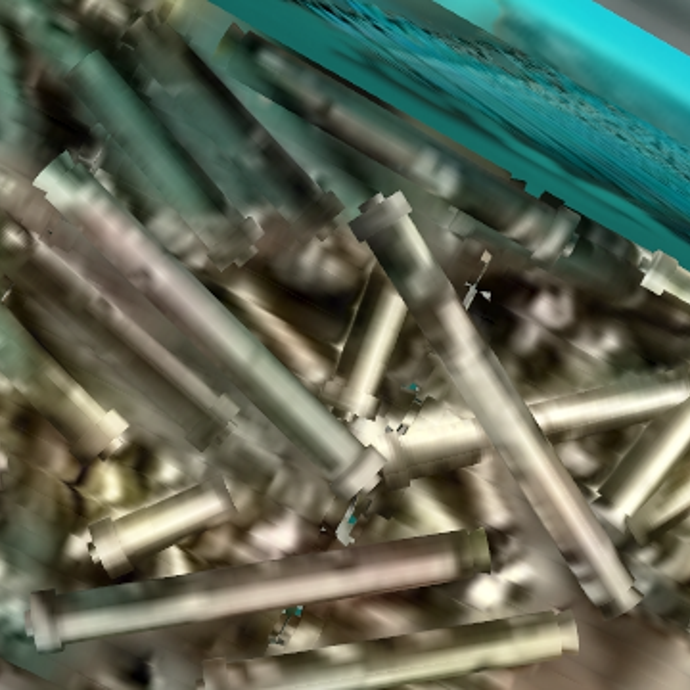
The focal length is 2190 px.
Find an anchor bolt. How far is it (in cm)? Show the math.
Position in the image: (114, 219)
Edge pixels: (49, 164), (373, 488)
Size in pixels = sqrt((373 - 49)^2 + (488 - 164)^2) = 458 px
Real size ≈ 7.7 cm
Distance from the camera = focal length * real size / size in pixels = 2190 * 7.7 / 458 = 36.8 cm
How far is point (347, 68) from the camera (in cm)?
37.5
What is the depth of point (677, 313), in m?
0.384
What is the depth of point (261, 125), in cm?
37.7
